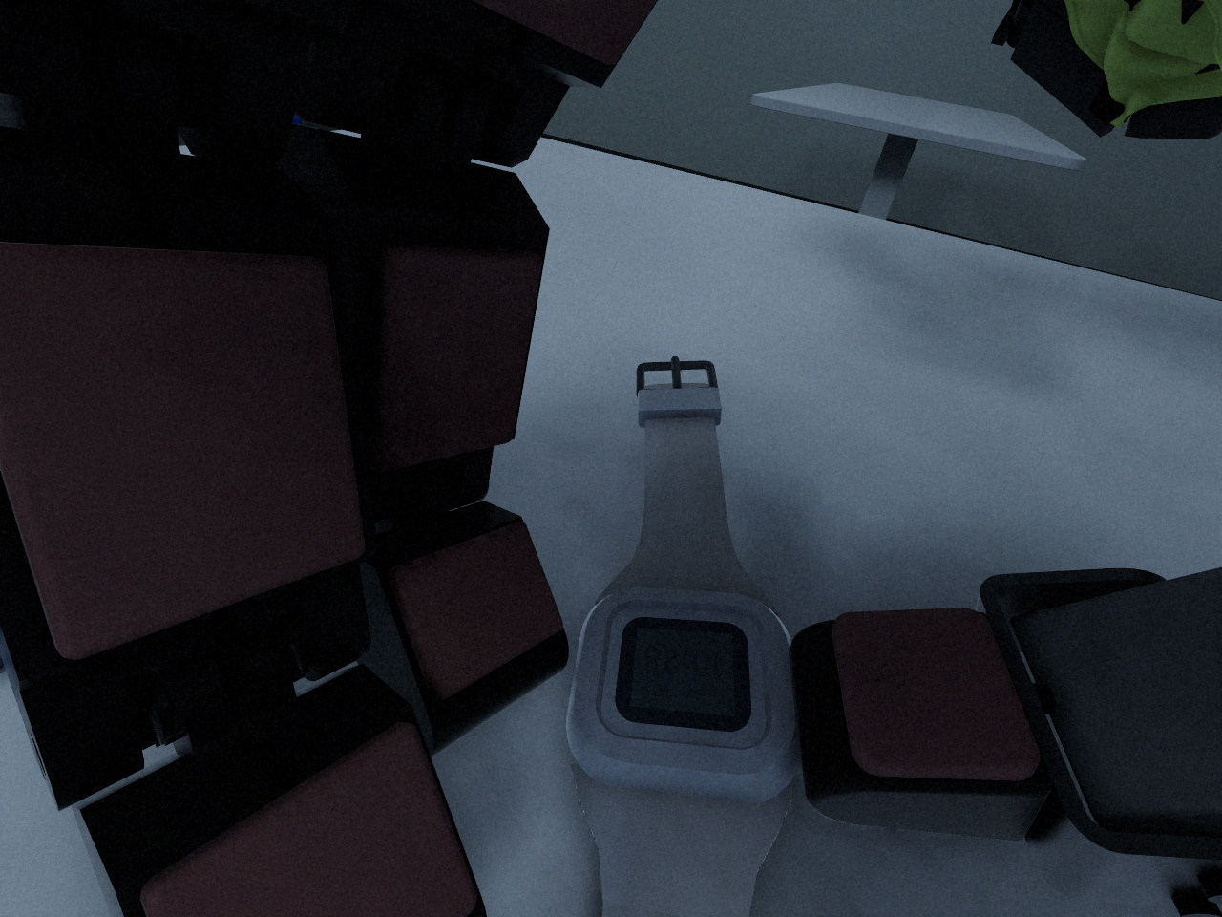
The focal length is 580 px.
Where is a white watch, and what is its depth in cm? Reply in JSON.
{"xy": [709, 742], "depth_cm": 8.3}
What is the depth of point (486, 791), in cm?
10.6
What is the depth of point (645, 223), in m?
0.417
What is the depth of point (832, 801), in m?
0.076
